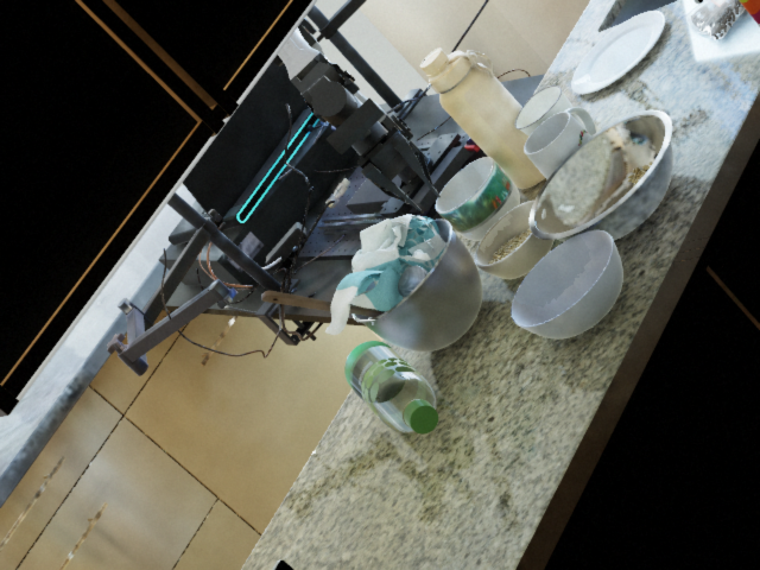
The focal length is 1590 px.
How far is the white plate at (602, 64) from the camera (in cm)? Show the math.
Real span ~ 19.1 cm
Edge pixels: (577, 93), (658, 11)
Apparent span = sqrt((658 - 577)**2 + (93 - 11)**2) = 115 px
Distance = focal length * real span / apparent span = 1590 * 19.1 / 115 = 264.1 cm
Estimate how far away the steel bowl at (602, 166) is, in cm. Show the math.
Real span ~ 22.1 cm
Edge pixels: (546, 239), (672, 131)
Apparent span = sqrt((672 - 546)**2 + (239 - 131)**2) = 166 px
Distance = focal length * real span / apparent span = 1590 * 22.1 / 166 = 211.7 cm
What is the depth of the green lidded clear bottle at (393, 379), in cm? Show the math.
Real span ~ 8.2 cm
Edge pixels: (368, 406), (409, 364)
Apparent span = sqrt((409 - 368)**2 + (406 - 364)**2) = 59 px
Distance = focal length * real span / apparent span = 1590 * 8.2 / 59 = 221.0 cm
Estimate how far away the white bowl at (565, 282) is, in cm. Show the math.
Real span ~ 15.4 cm
Edge pixels: (530, 331), (615, 245)
Apparent span = sqrt((615 - 530)**2 + (331 - 245)**2) = 121 px
Distance = focal length * real span / apparent span = 1590 * 15.4 / 121 = 202.4 cm
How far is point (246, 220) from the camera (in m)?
3.275
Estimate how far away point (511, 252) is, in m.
2.293
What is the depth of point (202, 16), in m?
1.684
